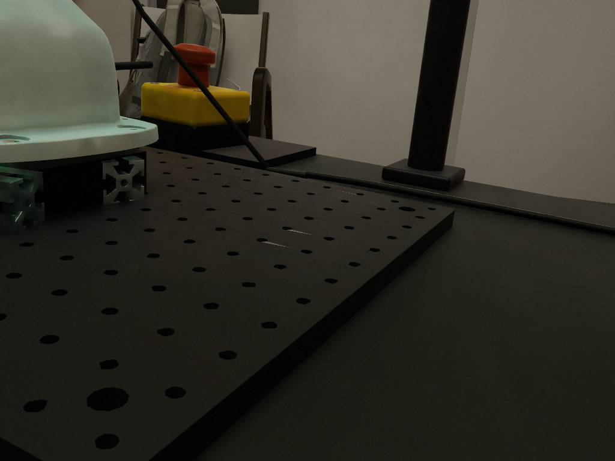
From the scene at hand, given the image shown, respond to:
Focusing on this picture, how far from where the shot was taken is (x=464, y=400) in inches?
7.70

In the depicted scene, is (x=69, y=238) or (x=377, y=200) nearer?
(x=69, y=238)

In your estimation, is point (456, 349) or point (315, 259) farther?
point (315, 259)

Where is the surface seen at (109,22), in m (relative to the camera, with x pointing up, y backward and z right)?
(0.713, -2.006, -0.678)

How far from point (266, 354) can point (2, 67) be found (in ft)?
0.645

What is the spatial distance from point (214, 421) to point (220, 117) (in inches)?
15.96

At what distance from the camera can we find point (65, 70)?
0.993 ft

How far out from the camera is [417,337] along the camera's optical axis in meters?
0.236

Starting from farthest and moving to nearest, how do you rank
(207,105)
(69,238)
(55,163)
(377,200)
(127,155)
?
(207,105), (377,200), (127,155), (55,163), (69,238)

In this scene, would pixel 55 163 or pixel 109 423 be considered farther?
pixel 55 163

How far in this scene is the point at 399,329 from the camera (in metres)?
0.241

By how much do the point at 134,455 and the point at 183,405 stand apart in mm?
22

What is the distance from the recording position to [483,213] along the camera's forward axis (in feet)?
1.415

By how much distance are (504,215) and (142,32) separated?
177.3 cm

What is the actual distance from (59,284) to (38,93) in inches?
4.59

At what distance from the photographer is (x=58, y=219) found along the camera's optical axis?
0.977 ft

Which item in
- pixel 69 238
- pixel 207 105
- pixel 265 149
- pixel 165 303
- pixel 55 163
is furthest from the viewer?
pixel 265 149

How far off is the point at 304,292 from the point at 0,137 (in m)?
0.166

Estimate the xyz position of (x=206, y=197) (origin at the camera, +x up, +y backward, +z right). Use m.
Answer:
(0.021, -0.362, -0.062)

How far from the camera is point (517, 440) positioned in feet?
0.581

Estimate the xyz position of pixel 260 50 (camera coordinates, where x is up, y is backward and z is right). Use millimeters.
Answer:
(582, -1895, -151)

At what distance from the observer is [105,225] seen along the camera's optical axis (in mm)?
294

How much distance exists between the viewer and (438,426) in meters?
0.181
